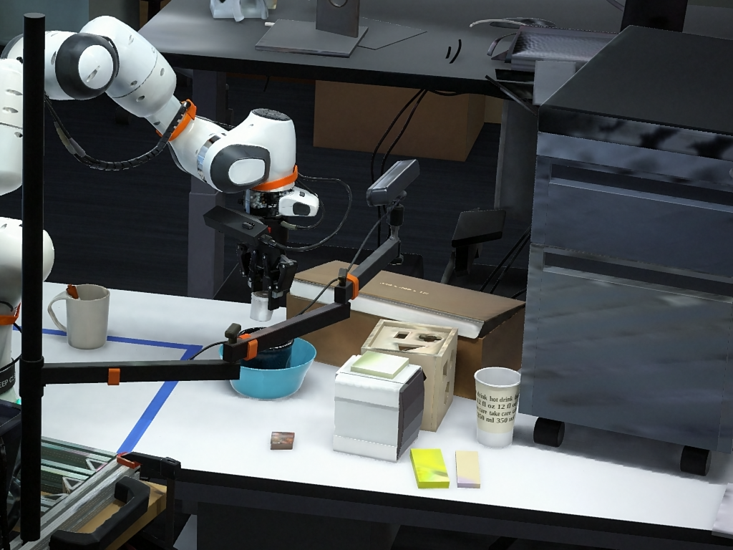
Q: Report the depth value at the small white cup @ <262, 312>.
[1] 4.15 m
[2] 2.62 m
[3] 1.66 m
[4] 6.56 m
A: [1] 4.15 m
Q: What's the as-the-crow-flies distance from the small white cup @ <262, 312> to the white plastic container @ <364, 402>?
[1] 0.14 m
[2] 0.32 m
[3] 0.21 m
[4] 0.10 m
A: [2] 0.32 m
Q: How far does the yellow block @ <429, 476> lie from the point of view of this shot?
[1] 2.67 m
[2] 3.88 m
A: [2] 3.88 m
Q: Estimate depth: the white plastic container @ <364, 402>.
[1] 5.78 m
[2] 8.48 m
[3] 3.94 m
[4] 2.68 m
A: [3] 3.94 m
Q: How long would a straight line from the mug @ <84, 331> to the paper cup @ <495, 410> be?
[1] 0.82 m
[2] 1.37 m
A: [1] 0.82 m
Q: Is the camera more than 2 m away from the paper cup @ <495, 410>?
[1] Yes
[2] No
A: [1] Yes
